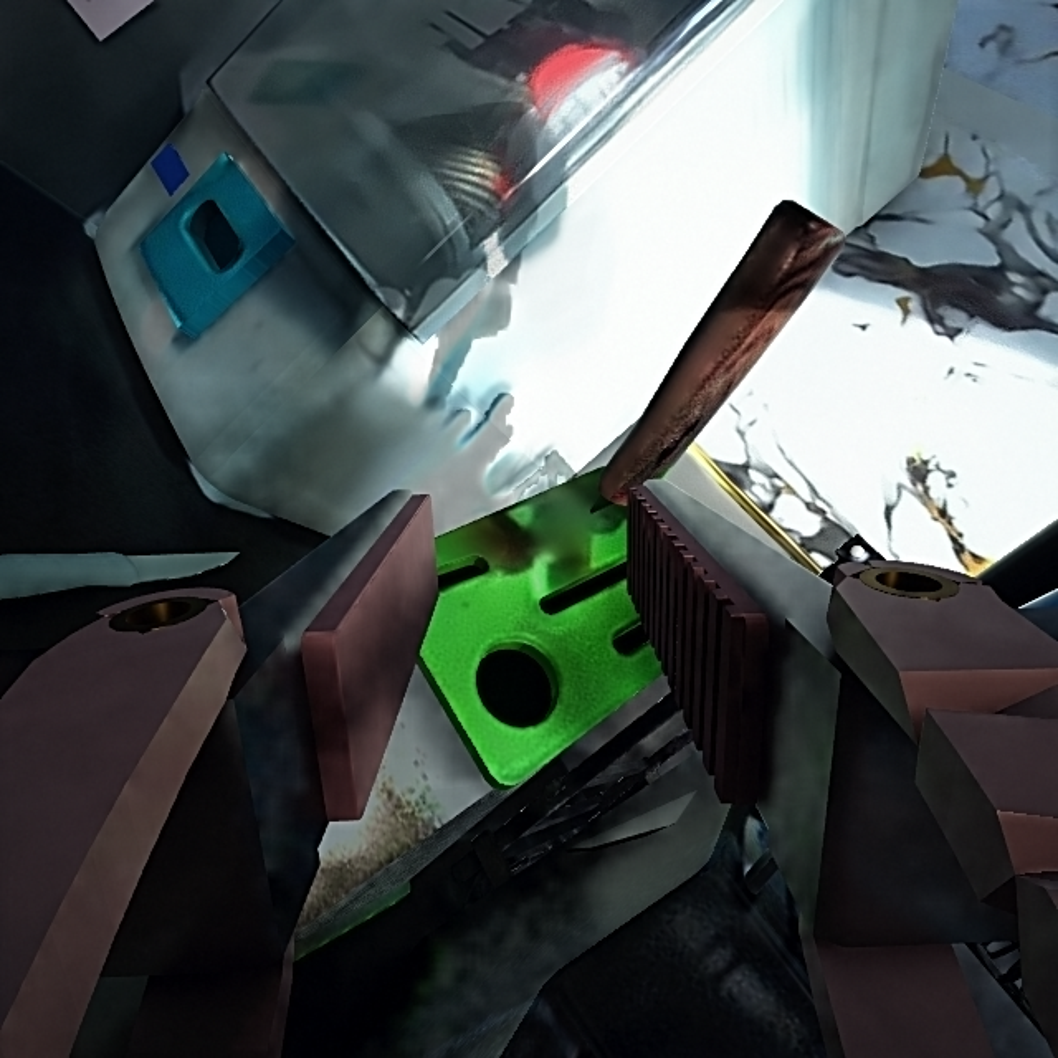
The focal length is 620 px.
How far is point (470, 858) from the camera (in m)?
0.345
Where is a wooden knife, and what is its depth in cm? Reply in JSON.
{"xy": [754, 316], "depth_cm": 17.2}
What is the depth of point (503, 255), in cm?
40.5
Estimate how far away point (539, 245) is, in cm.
42.1
